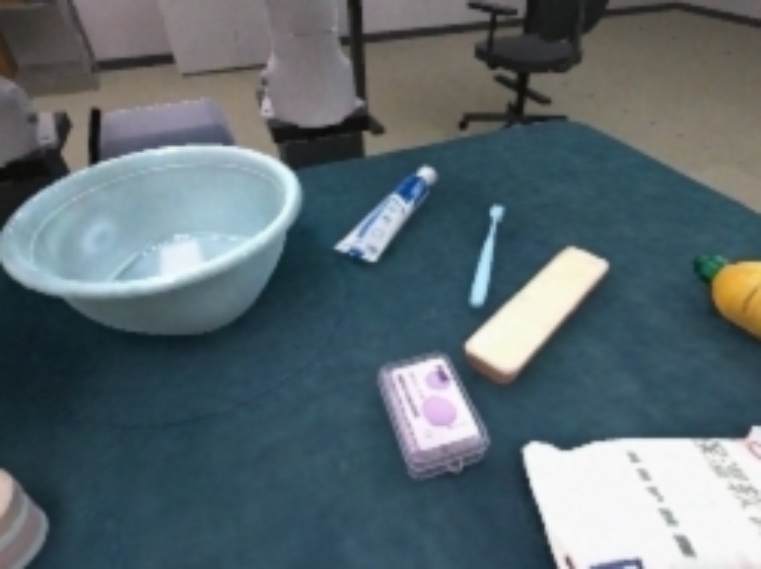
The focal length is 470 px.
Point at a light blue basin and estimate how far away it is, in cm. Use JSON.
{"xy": [111, 235], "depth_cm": 52.7}
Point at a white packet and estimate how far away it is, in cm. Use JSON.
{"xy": [680, 509], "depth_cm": 30.1}
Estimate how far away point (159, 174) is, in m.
0.55
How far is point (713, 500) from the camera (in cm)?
30.7
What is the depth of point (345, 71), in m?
0.81
